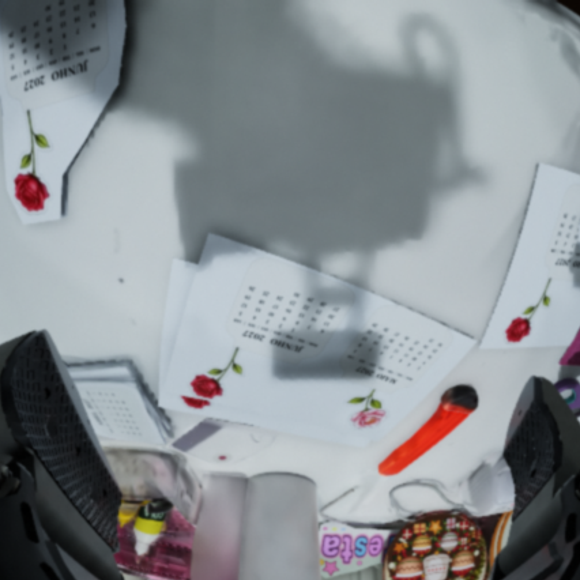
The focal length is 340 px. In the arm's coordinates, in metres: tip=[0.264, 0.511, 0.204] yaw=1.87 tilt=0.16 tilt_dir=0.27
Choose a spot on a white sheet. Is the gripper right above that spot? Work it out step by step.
White sheet: at (262, 341)
Going straight down, the gripper lands at: (297, 219)
Error right in the picture: about -0.024 m
Error up in the picture: about -0.087 m
Picture right, in the arm's axes = (cos(yaw), sin(yaw)) = (cos(1.87), sin(1.87)) = (-0.295, 0.956)
Picture up, in the arm's axes = (-sin(yaw), cos(yaw)) = (-0.956, -0.295)
Move = error right * picture right + error up * picture up = -0.024 * (-0.295, 0.956) + (-0.087) * (-0.956, -0.295) = (0.090, 0.003) m
New position = tip + move = (0.264, 0.511) + (0.090, 0.003) = (0.354, 0.514) m
Length of the move = sqrt(0.090^2 + 0.003^2) = 0.090 m
Lined up (within 0.02 m)? 0.090 >= 0.02, so no
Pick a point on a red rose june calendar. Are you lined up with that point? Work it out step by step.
Red rose june calendar: at (552, 249)
Going straight down, the gripper lands at: (297, 219)
Error right in the picture: about 0.181 m
Error up in the picture: about -0.004 m
Picture right, in the arm's axes = (cos(yaw), sin(yaw)) = (cos(1.87), sin(1.87)) = (-0.295, 0.956)
Picture up, in the arm's axes = (-sin(yaw), cos(yaw)) = (-0.956, -0.295)
Move = error right * picture right + error up * picture up = 0.181 * (-0.295, 0.956) + (-0.004) * (-0.956, -0.295) = (-0.050, 0.174) m
New position = tip + move = (0.264, 0.511) + (-0.050, 0.174) = (0.214, 0.685) m
Length of the move = sqrt((-0.050)^2 + 0.174^2) = 0.181 m
Lined up (within 0.02 m)? 0.181 >= 0.02, so no
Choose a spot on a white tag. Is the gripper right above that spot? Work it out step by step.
White tag: at (234, 443)
Going straight down, the gripper lands at: (297, 219)
Error right in the picture: about -0.059 m
Error up in the picture: about -0.229 m
Picture right, in the arm's axes = (cos(yaw), sin(yaw)) = (cos(1.87), sin(1.87)) = (-0.295, 0.956)
Picture up, in the arm's axes = (-sin(yaw), cos(yaw)) = (-0.956, -0.295)
Move = error right * picture right + error up * picture up = -0.059 * (-0.295, 0.956) + (-0.229) * (-0.956, -0.295) = (0.236, 0.011) m
New position = tip + move = (0.264, 0.511) + (0.236, 0.011) = (0.500, 0.522) m
Length of the move = sqrt(0.236^2 + 0.011^2) = 0.236 m
Lined up (within 0.02 m)? 0.236 >= 0.02, so no
